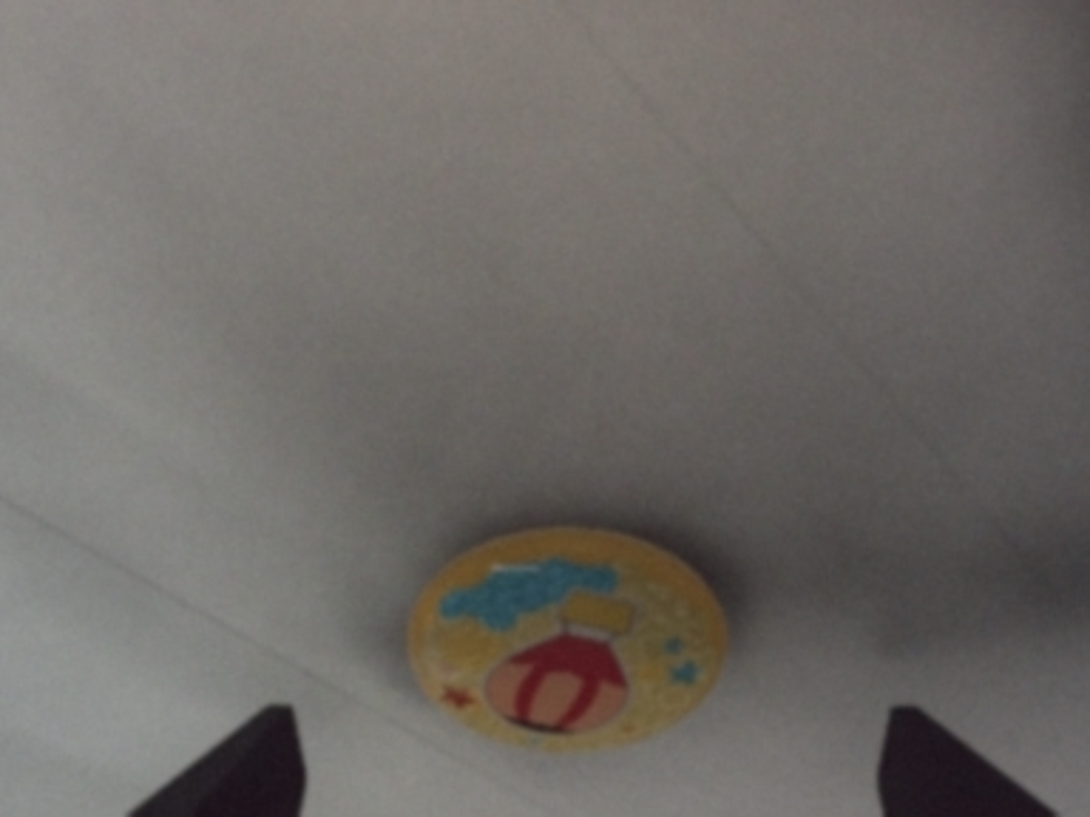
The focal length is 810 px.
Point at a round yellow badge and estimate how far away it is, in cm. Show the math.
Location: (520, 634)
Edges: (409, 639), (726, 639)
Size in the image = 726 - 409 = 317 px
Actual size: about 4.2 cm
Distance = focal length * actual size / size in the image = 810 * 4.2 / 317 = 10.7 cm
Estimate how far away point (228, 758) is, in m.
0.085
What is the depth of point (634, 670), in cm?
10.9
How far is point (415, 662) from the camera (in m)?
0.110
